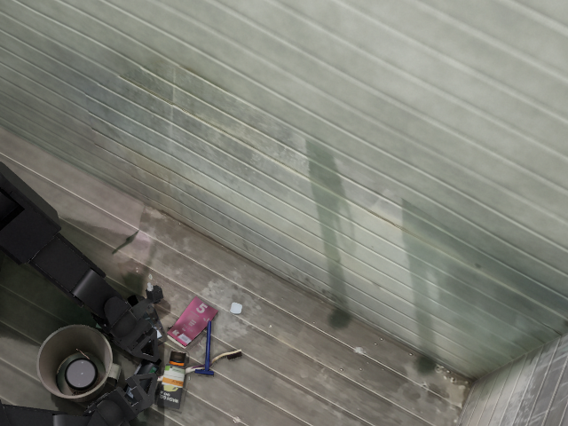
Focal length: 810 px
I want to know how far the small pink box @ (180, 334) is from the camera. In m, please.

1.73 metres

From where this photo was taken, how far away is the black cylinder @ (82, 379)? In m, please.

1.60 metres

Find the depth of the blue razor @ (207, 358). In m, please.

1.71 metres

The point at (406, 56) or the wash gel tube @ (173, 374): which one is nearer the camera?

the point at (406, 56)

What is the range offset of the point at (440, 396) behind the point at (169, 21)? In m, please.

0.57 metres

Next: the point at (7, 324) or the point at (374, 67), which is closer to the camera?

the point at (374, 67)

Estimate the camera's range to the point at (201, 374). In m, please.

1.71 metres

